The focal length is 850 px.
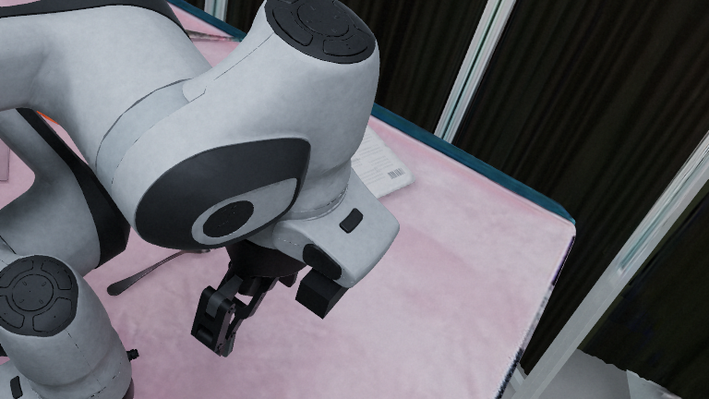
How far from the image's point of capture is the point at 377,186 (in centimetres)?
129.5

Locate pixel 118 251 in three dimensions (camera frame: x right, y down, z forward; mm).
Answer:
(-226, 50, 816)

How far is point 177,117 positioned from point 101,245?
0.36 meters

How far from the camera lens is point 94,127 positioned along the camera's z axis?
1.588 feet

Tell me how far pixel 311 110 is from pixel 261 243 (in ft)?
0.47

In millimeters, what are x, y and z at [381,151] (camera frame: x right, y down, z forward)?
(43, -75, 1342)

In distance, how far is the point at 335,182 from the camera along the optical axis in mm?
572

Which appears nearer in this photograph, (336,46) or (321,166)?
(336,46)

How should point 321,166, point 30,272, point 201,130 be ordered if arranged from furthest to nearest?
point 30,272 > point 321,166 > point 201,130

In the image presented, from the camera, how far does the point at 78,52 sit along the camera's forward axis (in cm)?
49.4

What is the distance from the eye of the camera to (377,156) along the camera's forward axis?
133.3 centimetres

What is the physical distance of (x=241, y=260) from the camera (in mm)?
637

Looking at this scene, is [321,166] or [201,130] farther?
[321,166]

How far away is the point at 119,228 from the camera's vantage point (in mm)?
795

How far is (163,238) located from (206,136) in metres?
0.07

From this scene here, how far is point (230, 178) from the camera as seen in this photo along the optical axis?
18.45 inches

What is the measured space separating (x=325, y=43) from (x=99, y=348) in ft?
1.28
